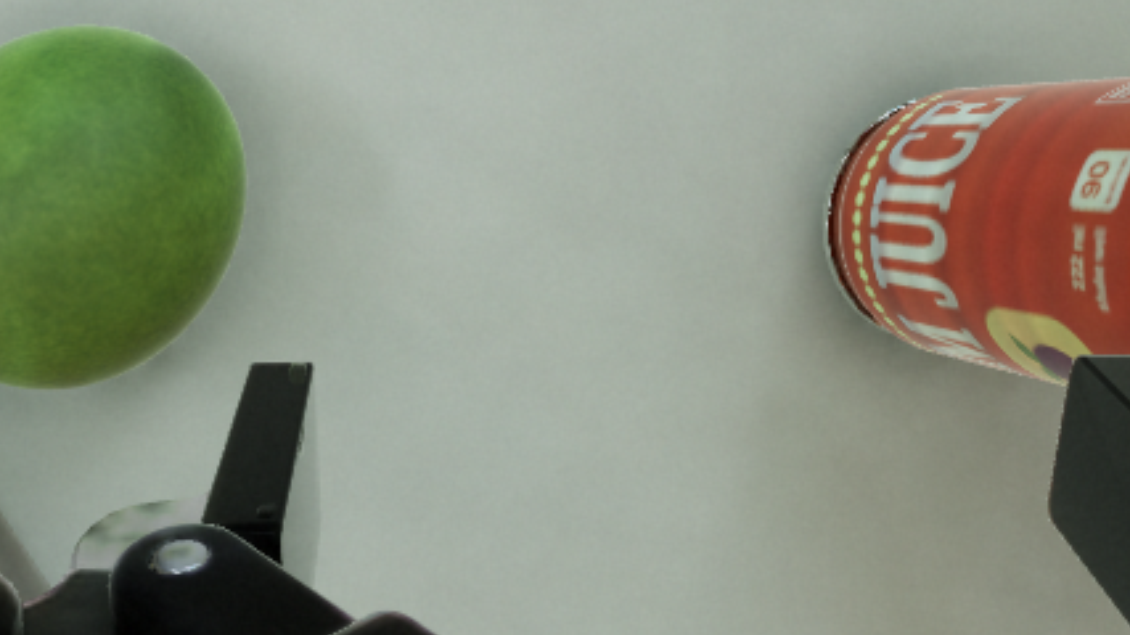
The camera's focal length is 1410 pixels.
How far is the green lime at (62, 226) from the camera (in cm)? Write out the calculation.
True span ≈ 5.8 cm
Edge pixels: (62, 26), (62, 388)
Span in the image = 388 − 26 = 362 px
Depth = focal length × true span ÷ span in the image = 1410 × 5.8 ÷ 362 = 22.6 cm
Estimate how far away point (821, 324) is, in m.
0.309
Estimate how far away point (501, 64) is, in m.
0.286
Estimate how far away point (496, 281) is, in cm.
29.0
